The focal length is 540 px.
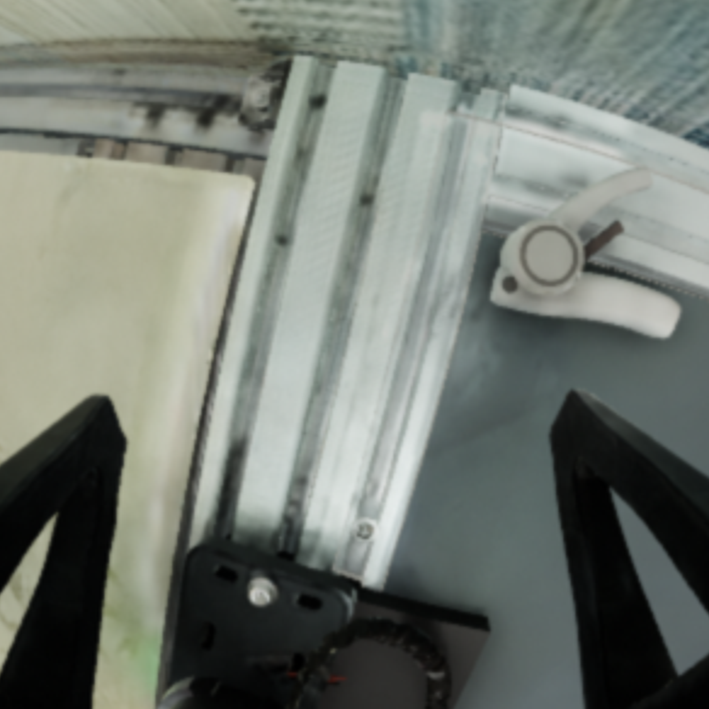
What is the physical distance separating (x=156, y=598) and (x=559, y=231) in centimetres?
23.7

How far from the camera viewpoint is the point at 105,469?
3.55 inches

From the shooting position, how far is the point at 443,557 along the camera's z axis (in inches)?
8.40

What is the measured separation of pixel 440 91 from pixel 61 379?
0.687ft

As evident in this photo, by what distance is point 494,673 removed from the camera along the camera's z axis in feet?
0.71

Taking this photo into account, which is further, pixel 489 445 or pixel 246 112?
pixel 246 112

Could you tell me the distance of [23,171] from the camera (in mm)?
219

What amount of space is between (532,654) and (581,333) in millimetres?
145

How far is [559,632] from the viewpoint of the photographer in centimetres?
21.1

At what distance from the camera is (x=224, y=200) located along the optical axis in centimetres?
21.0

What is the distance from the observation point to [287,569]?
20.0 cm

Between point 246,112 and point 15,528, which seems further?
point 246,112

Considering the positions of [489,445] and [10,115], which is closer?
[489,445]

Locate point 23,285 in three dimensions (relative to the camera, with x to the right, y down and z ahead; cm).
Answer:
(-15.8, -3.3, 22.5)

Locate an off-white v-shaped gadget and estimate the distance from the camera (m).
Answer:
[549, 265], 0.170 m

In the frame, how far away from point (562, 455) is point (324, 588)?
0.13 metres

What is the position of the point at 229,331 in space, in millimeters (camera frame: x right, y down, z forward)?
(-51, -9, 217)

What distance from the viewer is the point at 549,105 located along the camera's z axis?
0.19 meters
